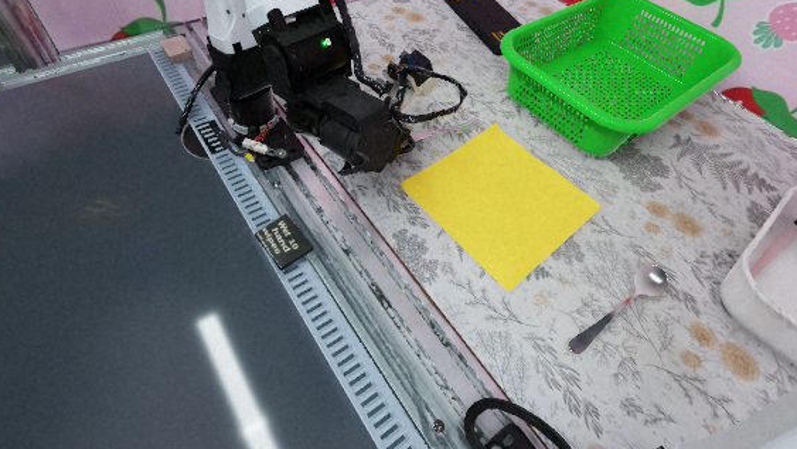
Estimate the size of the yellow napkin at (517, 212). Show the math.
Actual span ≈ 19.8 cm
Edges: (455, 150), (554, 249)
Span in pixels = √((554 − 455)² + (249 − 150)²) = 140 px
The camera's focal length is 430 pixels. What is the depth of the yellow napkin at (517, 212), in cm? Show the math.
Distance from the camera = focal length × actual span / span in pixels = 430 × 19.8 / 140 = 60.8 cm
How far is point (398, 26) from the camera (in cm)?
87.4
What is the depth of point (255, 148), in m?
0.591
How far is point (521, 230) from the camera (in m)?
0.567
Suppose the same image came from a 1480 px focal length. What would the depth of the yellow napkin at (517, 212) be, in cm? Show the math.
Distance from the camera = focal length × actual span / span in pixels = 1480 × 19.8 / 140 = 209.3 cm
